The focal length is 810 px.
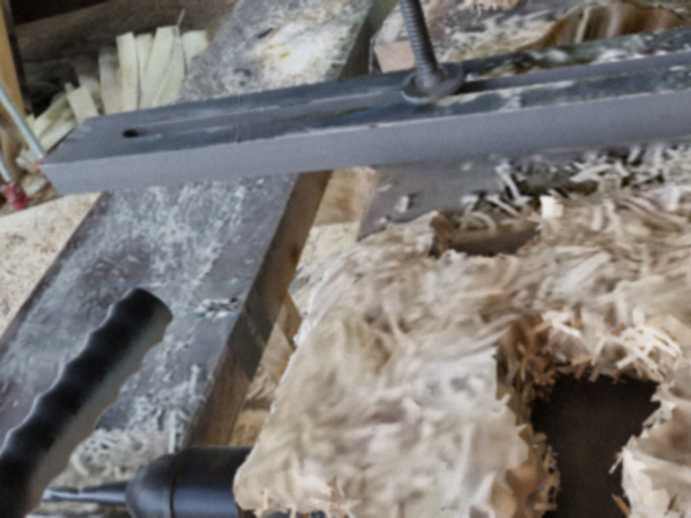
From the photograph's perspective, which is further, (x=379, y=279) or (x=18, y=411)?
(x=18, y=411)

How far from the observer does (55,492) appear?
41.4cm

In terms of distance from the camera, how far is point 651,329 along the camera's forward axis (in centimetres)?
22.5

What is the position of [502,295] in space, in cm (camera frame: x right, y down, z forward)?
(5.1, 1.2, 26.0)

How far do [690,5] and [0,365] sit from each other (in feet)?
1.64

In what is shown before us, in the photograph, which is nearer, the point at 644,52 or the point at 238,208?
the point at 644,52

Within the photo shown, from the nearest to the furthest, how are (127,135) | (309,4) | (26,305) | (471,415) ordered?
(471,415)
(127,135)
(26,305)
(309,4)

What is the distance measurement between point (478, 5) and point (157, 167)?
0.21 m

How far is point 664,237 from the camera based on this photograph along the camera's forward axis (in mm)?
259

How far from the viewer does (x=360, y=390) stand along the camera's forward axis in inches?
10.11

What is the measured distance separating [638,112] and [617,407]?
0.471 feet

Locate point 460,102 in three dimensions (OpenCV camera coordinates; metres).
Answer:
(0.054, -0.073, 0.376)

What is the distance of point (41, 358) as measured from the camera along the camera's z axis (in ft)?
1.87

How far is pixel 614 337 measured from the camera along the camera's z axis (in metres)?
0.24

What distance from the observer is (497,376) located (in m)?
0.23

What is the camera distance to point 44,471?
5.29 inches

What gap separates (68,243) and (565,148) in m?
0.46

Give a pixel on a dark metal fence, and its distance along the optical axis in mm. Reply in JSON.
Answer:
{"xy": [230, 131], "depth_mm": 431}
